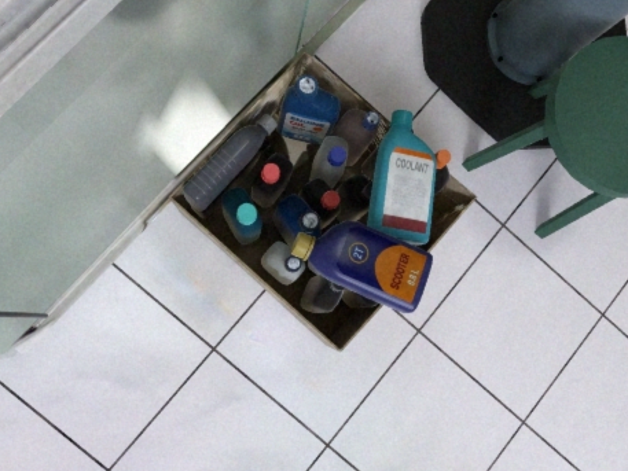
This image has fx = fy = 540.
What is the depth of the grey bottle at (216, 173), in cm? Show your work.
True span ≈ 19.7 cm
Edges: (189, 203), (262, 124)
Apparent span = √((262 - 189)² + (203 - 124)²) = 108 px
Distance = focal length × true span / apparent span = 540 × 19.7 / 108 = 98.5 cm
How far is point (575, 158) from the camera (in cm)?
90.6
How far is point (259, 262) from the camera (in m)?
1.115
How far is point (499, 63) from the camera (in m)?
1.185
